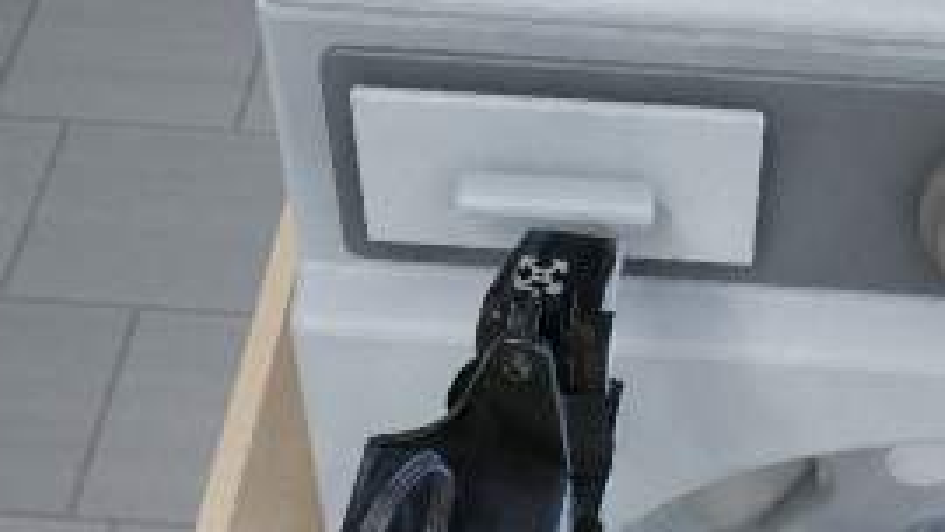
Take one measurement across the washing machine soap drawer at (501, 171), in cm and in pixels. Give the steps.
True size ≈ 10.0 cm
Endpoints: (361, 163), (759, 188)
Size in pixels = √((759 − 361)² + (188 − 163)²) = 399 px
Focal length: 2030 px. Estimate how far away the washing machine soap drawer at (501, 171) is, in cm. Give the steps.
Distance from the camera = focal length × true size / size in pixels = 2030 × 10.0 / 399 = 50.9 cm
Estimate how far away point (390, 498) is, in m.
0.408
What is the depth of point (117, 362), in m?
2.227
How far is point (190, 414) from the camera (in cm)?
218.2
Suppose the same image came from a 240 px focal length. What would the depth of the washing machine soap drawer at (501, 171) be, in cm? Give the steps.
Distance from the camera = focal length × true size / size in pixels = 240 × 10.0 / 399 = 6.0 cm
